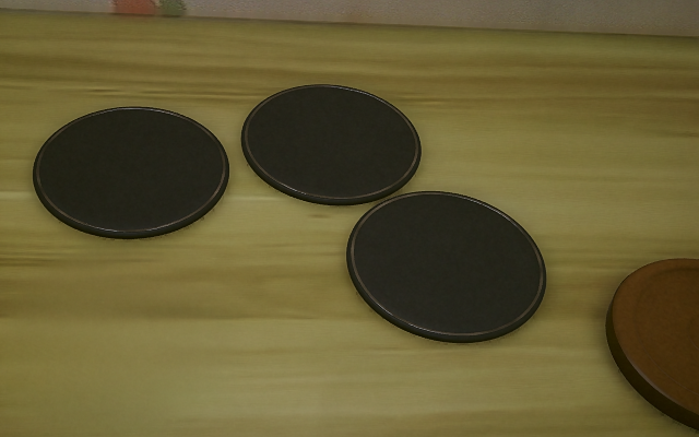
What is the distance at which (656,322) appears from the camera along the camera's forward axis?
1.693ft

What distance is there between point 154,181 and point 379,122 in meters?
0.15

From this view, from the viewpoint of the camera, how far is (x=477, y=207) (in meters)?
0.57

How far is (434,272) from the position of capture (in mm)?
534

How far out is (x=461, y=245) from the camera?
0.55m

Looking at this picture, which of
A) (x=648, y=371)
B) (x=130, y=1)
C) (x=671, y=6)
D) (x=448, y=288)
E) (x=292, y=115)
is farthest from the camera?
(x=671, y=6)

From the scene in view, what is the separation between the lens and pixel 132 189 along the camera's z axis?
555mm

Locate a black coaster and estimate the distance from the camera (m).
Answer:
[362,150], 0.599 m

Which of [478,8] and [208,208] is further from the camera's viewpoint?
[478,8]

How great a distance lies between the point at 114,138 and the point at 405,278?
195 millimetres

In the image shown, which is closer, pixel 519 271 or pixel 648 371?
pixel 648 371

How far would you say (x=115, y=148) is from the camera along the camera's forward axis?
578 mm

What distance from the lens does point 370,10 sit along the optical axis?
2.296 ft

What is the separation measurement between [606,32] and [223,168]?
32.6 cm

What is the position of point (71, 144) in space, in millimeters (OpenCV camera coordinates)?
(-162, -43, 576)

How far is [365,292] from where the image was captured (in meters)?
0.52

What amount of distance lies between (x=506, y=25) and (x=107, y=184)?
1.059 feet

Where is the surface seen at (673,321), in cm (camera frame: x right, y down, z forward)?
(17.0, 5.4, 51.8)
